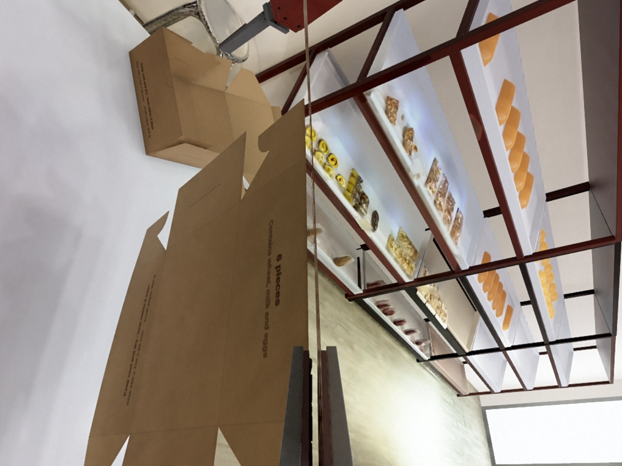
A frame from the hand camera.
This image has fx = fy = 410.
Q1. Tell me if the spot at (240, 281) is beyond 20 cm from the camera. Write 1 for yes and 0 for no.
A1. 1

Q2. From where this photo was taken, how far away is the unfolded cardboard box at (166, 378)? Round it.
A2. ~32 cm

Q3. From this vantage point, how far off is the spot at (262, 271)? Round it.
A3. ~27 cm

